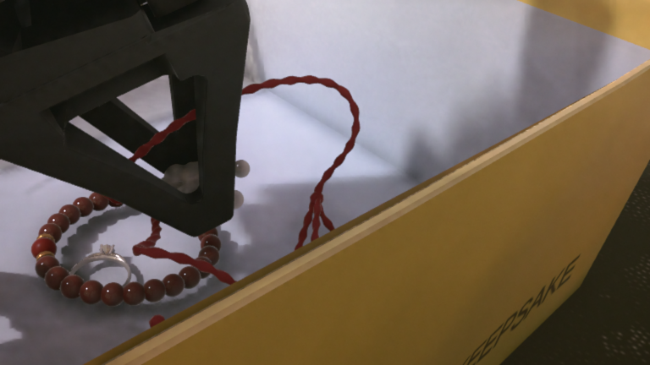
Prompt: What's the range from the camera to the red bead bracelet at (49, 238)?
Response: 20.7 cm

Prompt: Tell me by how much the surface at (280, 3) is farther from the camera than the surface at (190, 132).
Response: 10.2 cm

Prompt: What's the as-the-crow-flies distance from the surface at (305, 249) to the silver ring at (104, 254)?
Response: 15.9 cm

